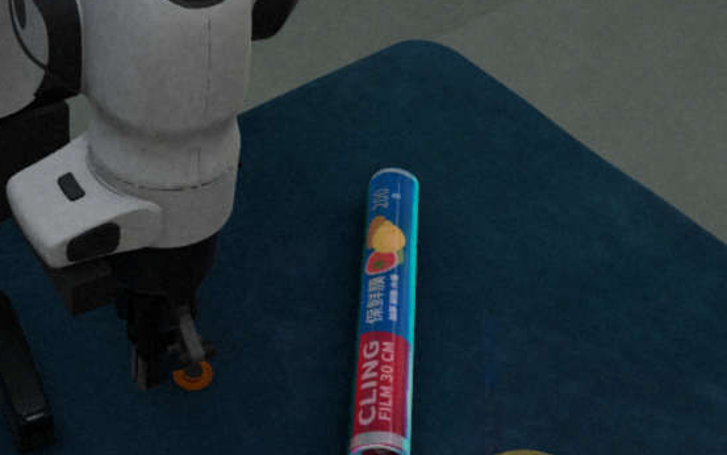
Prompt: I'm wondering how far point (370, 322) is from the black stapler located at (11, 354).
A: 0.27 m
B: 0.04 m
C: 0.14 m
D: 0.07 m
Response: A

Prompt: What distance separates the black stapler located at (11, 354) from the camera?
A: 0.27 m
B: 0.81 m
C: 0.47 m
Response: B

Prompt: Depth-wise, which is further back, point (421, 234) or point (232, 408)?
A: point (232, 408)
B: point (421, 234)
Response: B

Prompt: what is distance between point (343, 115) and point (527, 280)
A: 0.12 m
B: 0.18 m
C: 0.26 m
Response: C

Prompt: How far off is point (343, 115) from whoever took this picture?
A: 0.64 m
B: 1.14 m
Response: B

